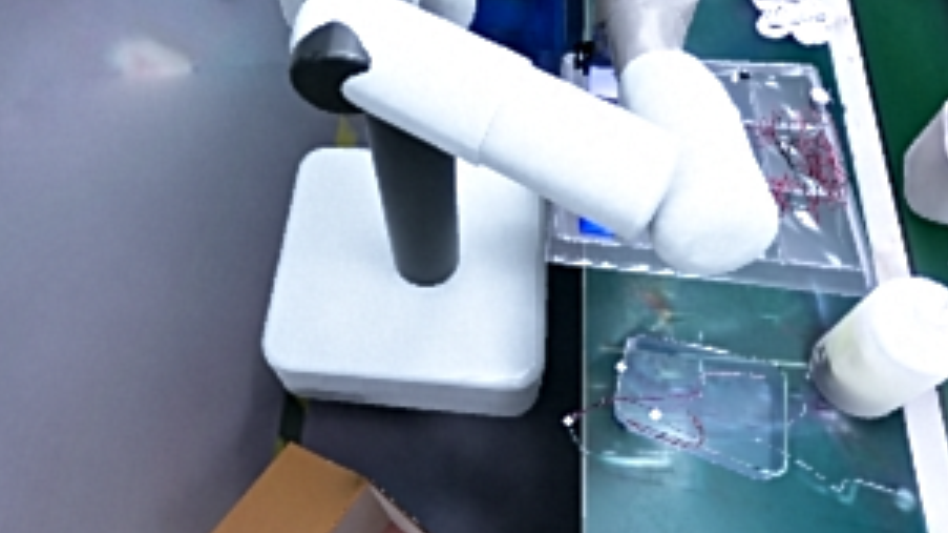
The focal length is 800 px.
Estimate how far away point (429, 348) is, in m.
1.437
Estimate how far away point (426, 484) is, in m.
1.562
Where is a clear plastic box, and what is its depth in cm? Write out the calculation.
Position in the image: (741, 405)
Edges: (617, 366), (786, 429)
Span in the image = √((786 − 617)² + (429 − 366)²) = 180 px
True span ≈ 19.1 cm
Distance = focal length × true span ÷ span in the image = 800 × 19.1 ÷ 180 = 84.9 cm
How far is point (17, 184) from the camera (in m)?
2.003
